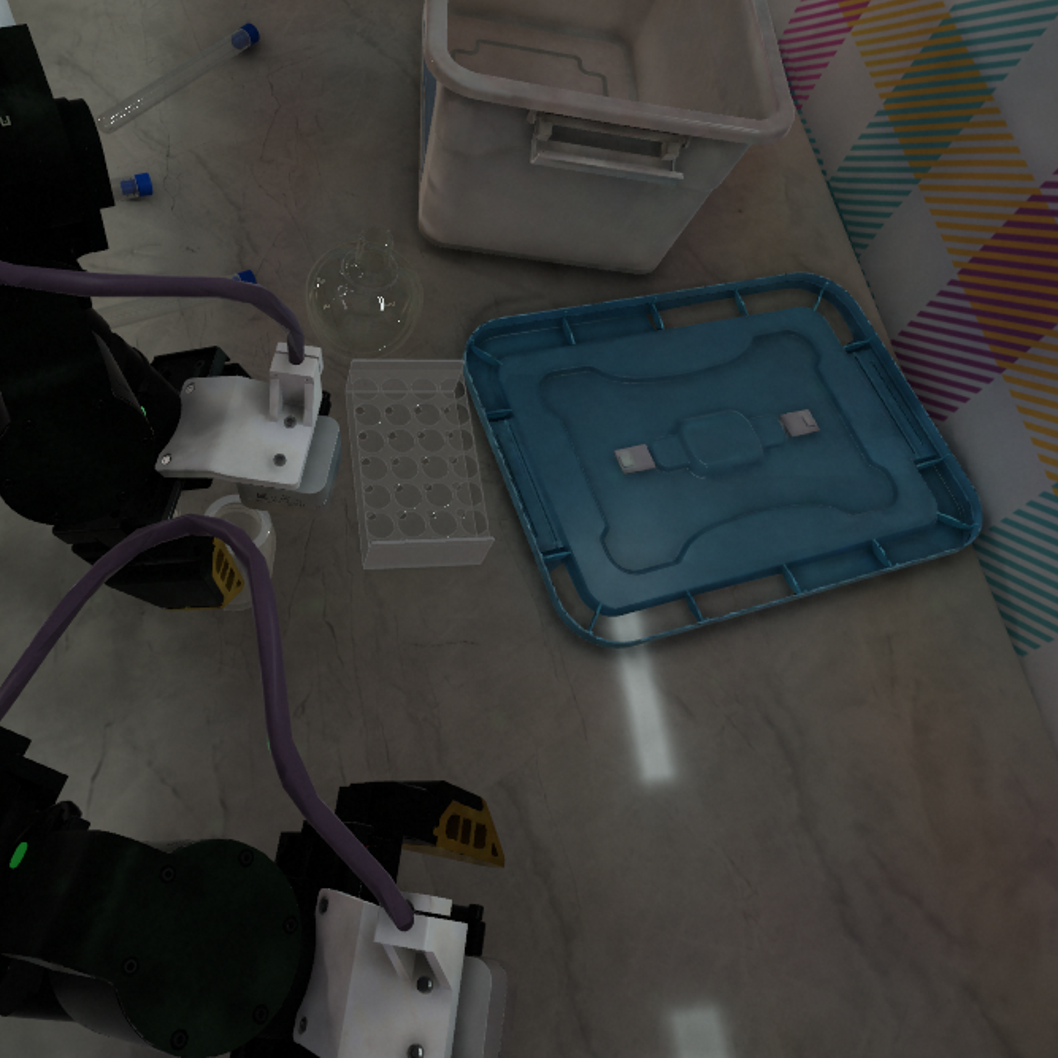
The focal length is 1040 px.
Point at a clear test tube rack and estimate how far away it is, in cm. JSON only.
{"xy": [424, 532], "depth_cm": 61.9}
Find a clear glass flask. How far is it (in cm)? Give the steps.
Location: (364, 300)
Endpoints: (331, 249), (395, 350)
Span in pixels = √((395 − 331)² + (350 − 249)²) = 120 px
True span ≈ 7.8 cm
Depth = focal length × true span / span in pixels = 1040 × 7.8 / 120 = 67.6 cm
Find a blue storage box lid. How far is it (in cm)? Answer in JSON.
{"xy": [760, 435], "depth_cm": 73.7}
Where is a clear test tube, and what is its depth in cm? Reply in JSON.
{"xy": [161, 91], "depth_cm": 77.6}
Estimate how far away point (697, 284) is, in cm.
80.6
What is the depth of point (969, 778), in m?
0.64
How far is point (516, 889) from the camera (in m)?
0.56
